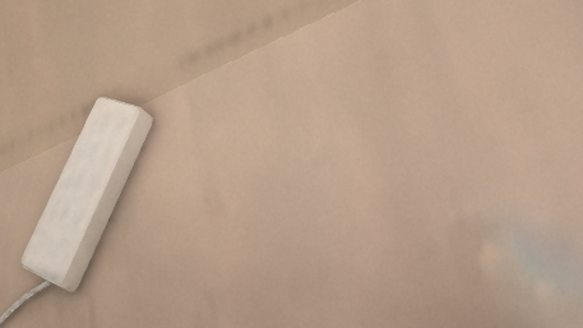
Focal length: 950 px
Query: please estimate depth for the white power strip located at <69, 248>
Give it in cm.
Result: about 114.3cm
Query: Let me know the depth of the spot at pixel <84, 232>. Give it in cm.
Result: about 114.3cm
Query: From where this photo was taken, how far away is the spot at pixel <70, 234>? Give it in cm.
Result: about 115.1cm
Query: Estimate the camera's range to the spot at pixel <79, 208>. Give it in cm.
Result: about 116.2cm
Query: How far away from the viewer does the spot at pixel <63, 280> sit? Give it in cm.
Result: about 112.7cm
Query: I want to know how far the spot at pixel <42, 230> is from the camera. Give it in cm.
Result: about 117.3cm
